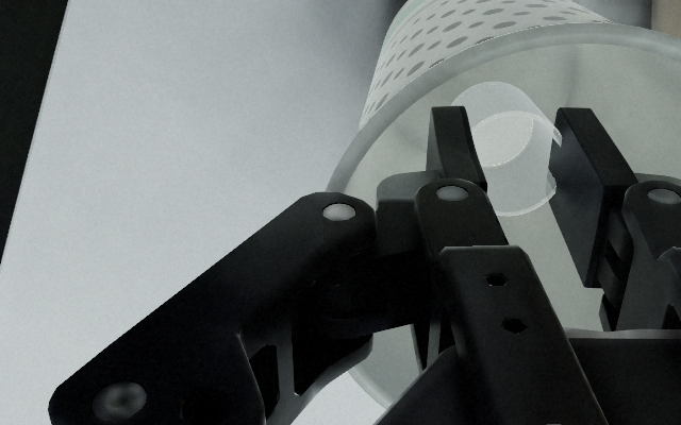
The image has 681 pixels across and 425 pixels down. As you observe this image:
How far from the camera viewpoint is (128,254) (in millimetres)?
274

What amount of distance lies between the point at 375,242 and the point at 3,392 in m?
0.240

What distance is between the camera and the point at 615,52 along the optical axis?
0.616 feet

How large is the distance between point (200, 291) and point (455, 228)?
0.039 meters

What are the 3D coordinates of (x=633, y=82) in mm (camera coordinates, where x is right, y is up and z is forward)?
(70, 31, 185)

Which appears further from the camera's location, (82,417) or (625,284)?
(625,284)

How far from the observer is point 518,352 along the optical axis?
0.282 ft

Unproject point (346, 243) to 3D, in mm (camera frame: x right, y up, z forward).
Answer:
(1, -5, 115)

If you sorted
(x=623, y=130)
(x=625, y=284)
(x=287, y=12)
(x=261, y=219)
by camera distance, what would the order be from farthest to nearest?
(x=261, y=219), (x=287, y=12), (x=623, y=130), (x=625, y=284)

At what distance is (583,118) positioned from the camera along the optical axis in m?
0.158

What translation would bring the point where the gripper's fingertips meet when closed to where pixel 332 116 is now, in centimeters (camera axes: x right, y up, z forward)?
(-3.8, 1.6, 7.6)

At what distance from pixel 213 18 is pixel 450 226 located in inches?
5.56

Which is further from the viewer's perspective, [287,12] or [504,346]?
[287,12]

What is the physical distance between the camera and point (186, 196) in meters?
0.261

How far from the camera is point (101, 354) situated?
3.64 inches

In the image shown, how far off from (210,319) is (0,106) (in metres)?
1.035

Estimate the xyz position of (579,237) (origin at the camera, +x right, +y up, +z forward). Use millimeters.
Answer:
(45, -5, 148)

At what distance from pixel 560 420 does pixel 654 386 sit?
1.9cm

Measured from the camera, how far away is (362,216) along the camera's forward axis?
11.9 centimetres

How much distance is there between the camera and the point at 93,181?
260mm

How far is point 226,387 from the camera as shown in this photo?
87mm

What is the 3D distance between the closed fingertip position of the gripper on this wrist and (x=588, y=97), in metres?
0.062

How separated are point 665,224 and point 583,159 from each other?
32 millimetres

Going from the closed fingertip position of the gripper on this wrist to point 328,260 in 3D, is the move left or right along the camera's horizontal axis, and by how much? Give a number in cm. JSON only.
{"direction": "left", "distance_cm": 3.8}

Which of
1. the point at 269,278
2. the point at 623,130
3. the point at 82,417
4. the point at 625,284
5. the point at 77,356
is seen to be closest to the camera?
the point at 82,417

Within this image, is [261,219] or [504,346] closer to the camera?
[504,346]

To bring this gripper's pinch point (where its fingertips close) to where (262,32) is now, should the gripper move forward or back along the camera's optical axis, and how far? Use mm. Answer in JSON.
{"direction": "forward", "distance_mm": 63}
